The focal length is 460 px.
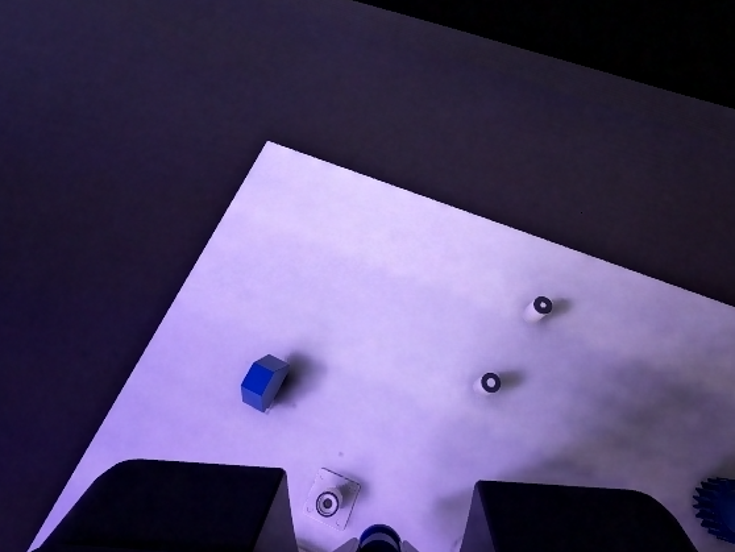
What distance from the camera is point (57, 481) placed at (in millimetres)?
199

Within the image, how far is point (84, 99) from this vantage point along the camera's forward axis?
0.861 feet

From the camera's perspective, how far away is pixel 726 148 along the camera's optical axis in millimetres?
240

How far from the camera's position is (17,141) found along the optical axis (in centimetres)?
25.5

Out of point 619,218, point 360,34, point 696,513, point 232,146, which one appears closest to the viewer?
point 696,513

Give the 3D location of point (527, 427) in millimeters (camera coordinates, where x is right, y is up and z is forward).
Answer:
(66, -63, 193)

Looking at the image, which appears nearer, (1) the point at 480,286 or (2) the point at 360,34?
(1) the point at 480,286

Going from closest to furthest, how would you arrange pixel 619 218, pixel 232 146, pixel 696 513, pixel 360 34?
pixel 696 513, pixel 619 218, pixel 232 146, pixel 360 34

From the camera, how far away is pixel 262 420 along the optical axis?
0.198 m

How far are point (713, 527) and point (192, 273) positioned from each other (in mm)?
236

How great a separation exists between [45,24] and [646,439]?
15.40 inches

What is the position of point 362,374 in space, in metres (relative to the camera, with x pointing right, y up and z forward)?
(-0.002, -0.043, 0.203)

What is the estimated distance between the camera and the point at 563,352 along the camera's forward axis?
0.203 metres

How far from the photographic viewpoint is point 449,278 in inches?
8.47

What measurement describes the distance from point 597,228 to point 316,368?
5.99 inches

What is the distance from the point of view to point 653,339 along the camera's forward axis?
20.3 centimetres

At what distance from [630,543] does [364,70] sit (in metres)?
0.264

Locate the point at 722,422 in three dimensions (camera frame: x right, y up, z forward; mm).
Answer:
(147, -60, 191)

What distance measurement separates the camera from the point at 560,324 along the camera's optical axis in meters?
0.207

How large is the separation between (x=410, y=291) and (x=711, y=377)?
0.134 meters

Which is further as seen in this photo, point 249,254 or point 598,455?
point 249,254

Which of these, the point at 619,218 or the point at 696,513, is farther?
the point at 619,218

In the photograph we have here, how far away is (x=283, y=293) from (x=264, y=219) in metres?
0.040
